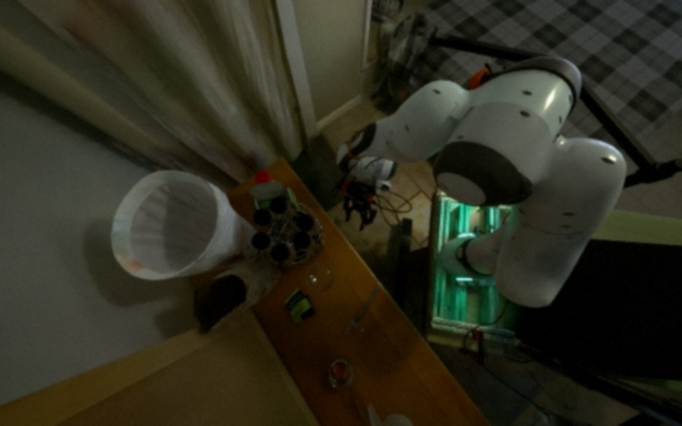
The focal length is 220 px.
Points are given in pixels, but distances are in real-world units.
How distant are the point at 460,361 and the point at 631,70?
1938mm

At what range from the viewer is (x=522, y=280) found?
0.428 meters

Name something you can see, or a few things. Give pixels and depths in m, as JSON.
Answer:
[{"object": "white bucket", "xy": [196, 236], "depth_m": 0.696}, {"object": "clear drinking glass", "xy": [317, 272], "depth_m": 0.753}, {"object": "bag", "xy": [216, 294], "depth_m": 0.616}, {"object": "spice rack", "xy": [288, 242], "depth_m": 0.781}]

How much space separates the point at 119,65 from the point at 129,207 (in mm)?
508

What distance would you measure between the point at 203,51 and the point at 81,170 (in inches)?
22.71

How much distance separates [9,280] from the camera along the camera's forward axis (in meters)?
0.380

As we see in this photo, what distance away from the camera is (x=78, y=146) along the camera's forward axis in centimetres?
75.1

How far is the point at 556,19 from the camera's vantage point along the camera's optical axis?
4.344ft

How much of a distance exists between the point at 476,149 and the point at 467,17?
5.397 ft

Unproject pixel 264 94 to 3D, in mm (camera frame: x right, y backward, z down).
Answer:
(-380, -1109, -593)

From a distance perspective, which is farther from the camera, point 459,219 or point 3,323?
point 459,219

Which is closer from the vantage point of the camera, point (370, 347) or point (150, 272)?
point (150, 272)

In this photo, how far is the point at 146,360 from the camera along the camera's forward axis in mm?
364

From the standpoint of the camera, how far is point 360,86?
183.7cm

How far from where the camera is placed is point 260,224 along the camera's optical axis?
0.566 metres

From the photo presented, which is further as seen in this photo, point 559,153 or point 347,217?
point 347,217

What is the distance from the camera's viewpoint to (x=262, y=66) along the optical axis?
1010 mm

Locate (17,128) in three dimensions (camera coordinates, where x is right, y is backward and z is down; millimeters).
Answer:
(-862, -592, -226)
